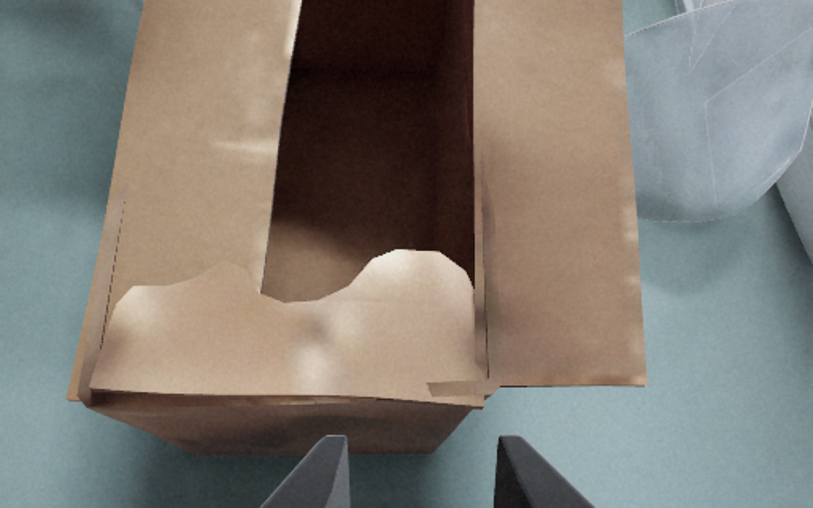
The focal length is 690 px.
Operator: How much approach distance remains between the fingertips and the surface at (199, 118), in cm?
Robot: Around 15.0 centimetres forward.
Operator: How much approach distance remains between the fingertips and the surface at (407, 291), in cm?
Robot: Around 11.0 centimetres forward.
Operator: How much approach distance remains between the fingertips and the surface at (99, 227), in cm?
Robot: Around 26.3 centimetres forward.
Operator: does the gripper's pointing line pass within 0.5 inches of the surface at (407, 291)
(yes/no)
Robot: No.
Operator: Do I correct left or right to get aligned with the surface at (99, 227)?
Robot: Should be left.
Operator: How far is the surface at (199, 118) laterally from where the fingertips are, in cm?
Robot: From here, 6.9 centimetres to the left.
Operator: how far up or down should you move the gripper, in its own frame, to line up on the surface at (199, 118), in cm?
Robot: The gripper's vertical error to the surface at (199, 118), expressed in its own frame, is 1.1 centimetres up.
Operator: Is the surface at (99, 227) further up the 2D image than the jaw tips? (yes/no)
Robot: Yes.
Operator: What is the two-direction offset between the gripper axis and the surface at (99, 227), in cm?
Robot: Aligning the claw with the surface at (99, 227) in the gripper frame takes 16.2 centimetres to the left and 7.4 centimetres down.
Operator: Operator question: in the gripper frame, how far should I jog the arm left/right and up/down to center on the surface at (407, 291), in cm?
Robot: It's 0.2 centimetres to the left and 3.1 centimetres down.
